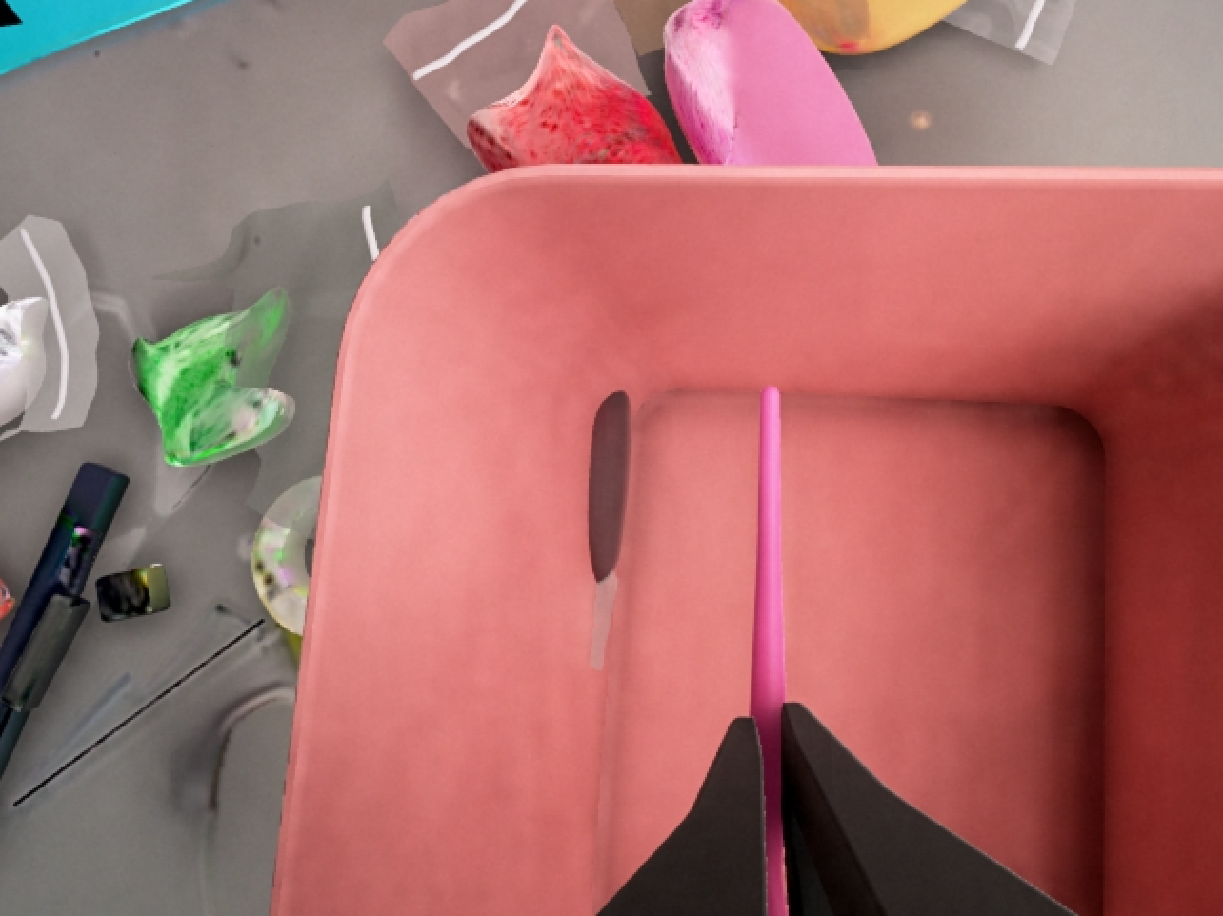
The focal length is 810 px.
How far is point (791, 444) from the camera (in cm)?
20.0
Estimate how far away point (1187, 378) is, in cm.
14.6
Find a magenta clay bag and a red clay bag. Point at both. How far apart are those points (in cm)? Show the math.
Magenta clay bag: pixel (707, 12), depth ≈ 19.6 cm
Red clay bag: pixel (549, 19), depth ≈ 21.5 cm
Gap in the image plane ≈ 4.3 cm
Depth gap = 21.5 − 19.6 = 1.9 cm
Distance = √(gap in the image plane² + depth gap²) = √(4.3² + 1.9²) = 4.7 cm
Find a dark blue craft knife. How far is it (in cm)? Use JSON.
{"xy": [46, 638], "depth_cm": 21.3}
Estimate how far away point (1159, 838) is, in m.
0.156
